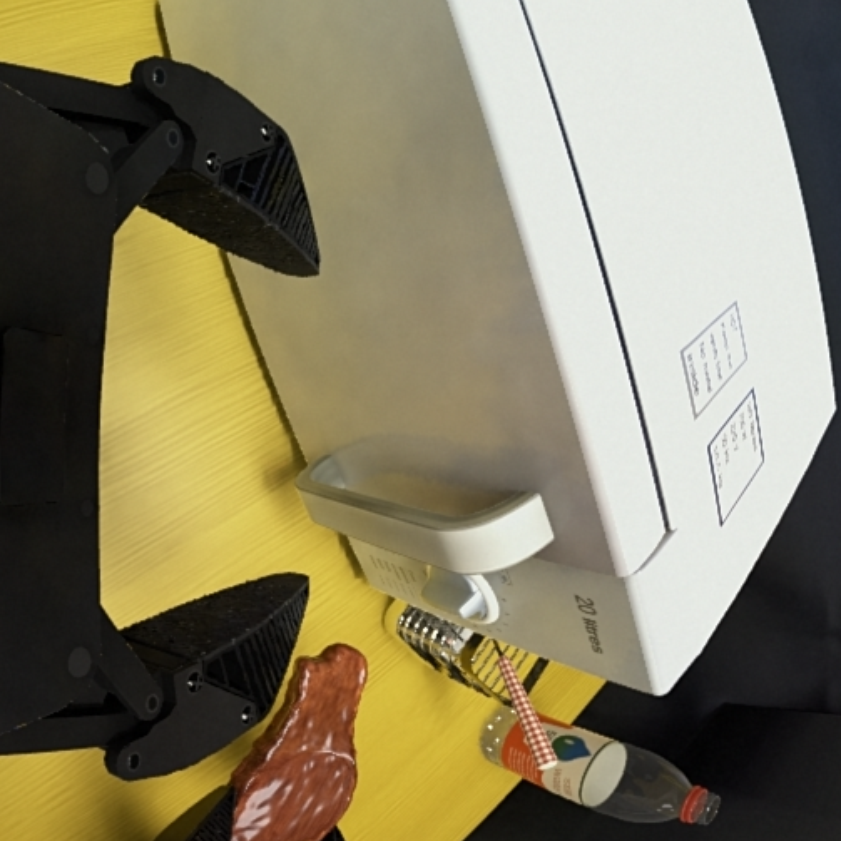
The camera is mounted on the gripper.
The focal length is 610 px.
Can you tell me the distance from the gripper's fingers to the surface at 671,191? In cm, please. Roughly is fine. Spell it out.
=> seventeen centimetres
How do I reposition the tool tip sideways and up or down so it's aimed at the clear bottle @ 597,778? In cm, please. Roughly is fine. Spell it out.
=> right by nine centimetres; down by twenty-eight centimetres
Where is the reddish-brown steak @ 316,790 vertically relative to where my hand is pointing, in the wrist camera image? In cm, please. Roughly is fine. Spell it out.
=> down by nineteen centimetres
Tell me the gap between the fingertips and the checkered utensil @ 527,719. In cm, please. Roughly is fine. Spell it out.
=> twenty-eight centimetres
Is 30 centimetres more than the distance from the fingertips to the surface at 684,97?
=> yes
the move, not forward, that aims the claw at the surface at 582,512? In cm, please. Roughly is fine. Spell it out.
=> right by eight centimetres; down by three centimetres
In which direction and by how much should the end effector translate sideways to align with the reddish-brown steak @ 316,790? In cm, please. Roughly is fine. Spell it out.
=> left by five centimetres
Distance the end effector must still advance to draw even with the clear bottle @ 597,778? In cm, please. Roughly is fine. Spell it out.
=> twenty-five centimetres
